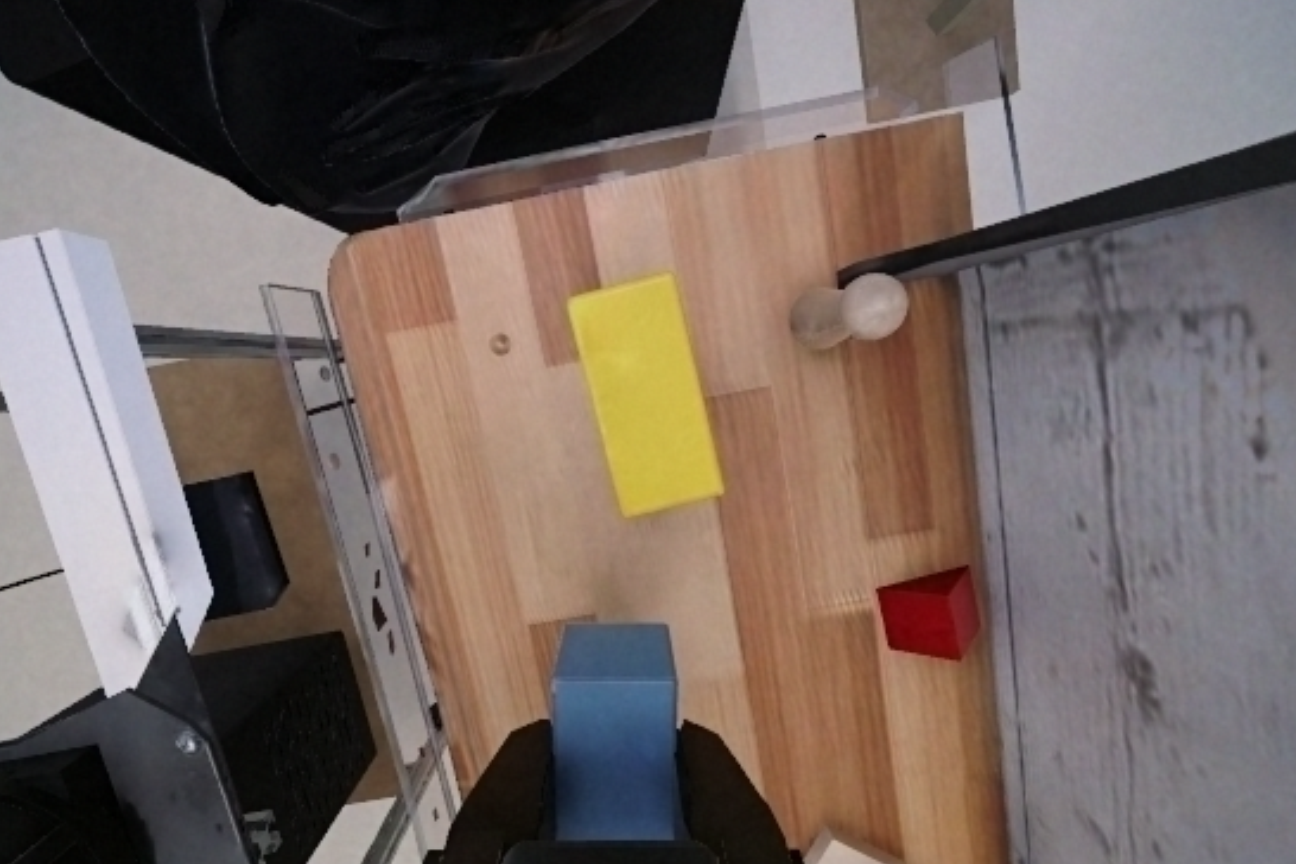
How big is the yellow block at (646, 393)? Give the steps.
Real span ≈ 5.9 cm
Edges: (619, 285), (675, 507)
Apparent span = √((675 - 619)² + (507 - 285)²) = 229 px
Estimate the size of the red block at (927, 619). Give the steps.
Real span ≈ 3.8 cm
Edges: (885, 628), (977, 610)
Apparent span = √((977 - 885)² + (628 - 610)²) = 94 px
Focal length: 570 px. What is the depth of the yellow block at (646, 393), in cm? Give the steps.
Distance from the camera = focal length · real span / apparent span = 570 · 5.9 / 229 = 14.7 cm
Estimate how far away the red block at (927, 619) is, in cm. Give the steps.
Distance from the camera = focal length · real span / apparent span = 570 · 3.8 / 94 = 23.0 cm
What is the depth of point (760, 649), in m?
0.250
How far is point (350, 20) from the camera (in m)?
0.230
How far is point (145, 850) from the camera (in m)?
0.238
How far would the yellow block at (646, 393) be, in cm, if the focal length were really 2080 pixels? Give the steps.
Distance from the camera = focal length · real span / apparent span = 2080 · 5.9 / 229 = 53.6 cm
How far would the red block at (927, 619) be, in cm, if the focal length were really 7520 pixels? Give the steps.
Distance from the camera = focal length · real span / apparent span = 7520 · 3.8 / 94 = 304.0 cm
